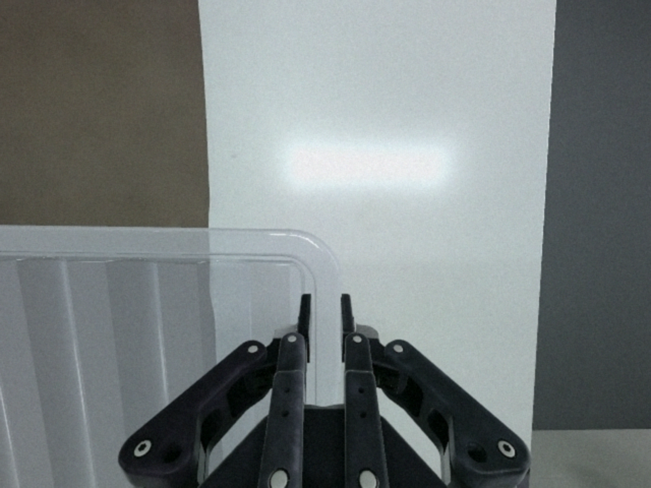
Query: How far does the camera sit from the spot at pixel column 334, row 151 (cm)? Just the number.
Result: 36.9
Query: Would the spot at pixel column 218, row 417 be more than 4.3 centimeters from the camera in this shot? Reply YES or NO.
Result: YES
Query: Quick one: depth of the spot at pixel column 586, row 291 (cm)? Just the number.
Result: 114.4
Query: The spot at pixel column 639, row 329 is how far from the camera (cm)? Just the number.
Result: 115.9
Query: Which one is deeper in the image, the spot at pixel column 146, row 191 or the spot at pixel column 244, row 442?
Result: spot at pixel column 146, row 191
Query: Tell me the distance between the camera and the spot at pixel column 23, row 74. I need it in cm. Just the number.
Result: 36.0
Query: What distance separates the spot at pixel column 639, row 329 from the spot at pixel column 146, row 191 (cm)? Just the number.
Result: 191.9
